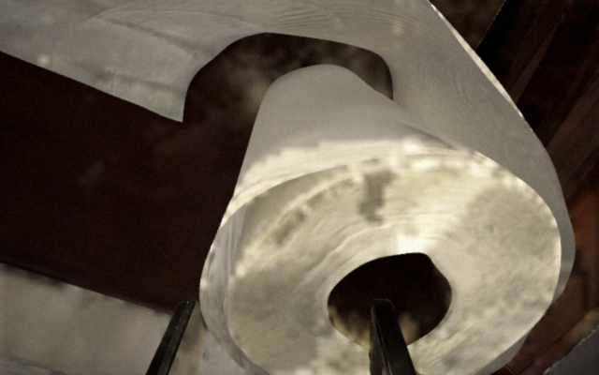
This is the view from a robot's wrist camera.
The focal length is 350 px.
Q1. How far away does the point at 428,114 sit from the point where this was shot?
Options: 13.9cm | 25.8cm | 7.5cm | 4.0cm
A1. 25.8cm

Q2. Is the point at 532,147 set back farther from the camera than the point at 28,277?
Options: Yes | No
A2. No

Q3. Estimate depth: the point at 310,206.
Options: 10.7cm | 20.5cm | 2.9cm | 5.6cm
A3. 10.7cm

Q4. Can you estimate how far the point at 259,50 is from the point at 224,335?
Options: 28.6cm | 19.9cm
A4. 28.6cm

Q5. Tell me: the point at 275,298 or the point at 259,50, which is nearer the camera?
Options: the point at 259,50 | the point at 275,298
A5. the point at 275,298

Q6. Find the real distance, not the image one, between the point at 428,114 and the point at 532,147.
Options: 14.4cm | 24.3cm
A6. 14.4cm

